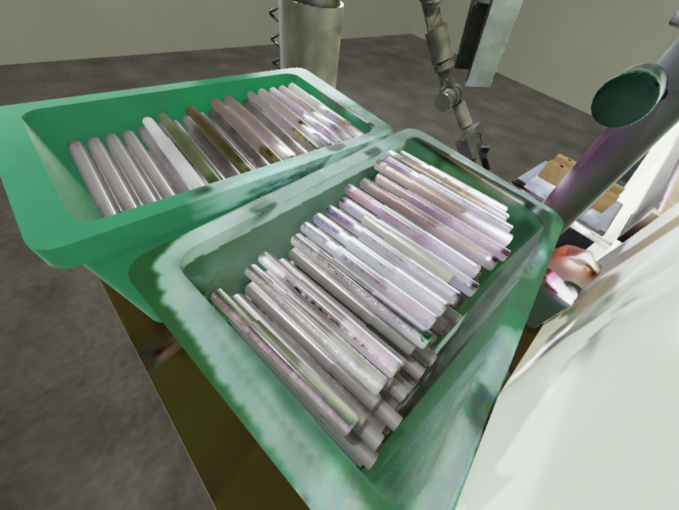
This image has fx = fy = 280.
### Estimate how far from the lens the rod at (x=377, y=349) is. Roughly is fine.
roughly 18 centimetres

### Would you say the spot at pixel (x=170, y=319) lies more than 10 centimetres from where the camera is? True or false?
true

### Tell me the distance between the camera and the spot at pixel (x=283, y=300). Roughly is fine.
roughly 19 centimetres

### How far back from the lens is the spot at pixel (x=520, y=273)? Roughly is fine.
roughly 20 centimetres

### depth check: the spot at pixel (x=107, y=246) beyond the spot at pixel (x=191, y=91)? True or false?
false

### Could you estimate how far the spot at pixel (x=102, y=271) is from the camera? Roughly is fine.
roughly 20 centimetres

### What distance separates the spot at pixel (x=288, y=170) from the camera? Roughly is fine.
roughly 24 centimetres

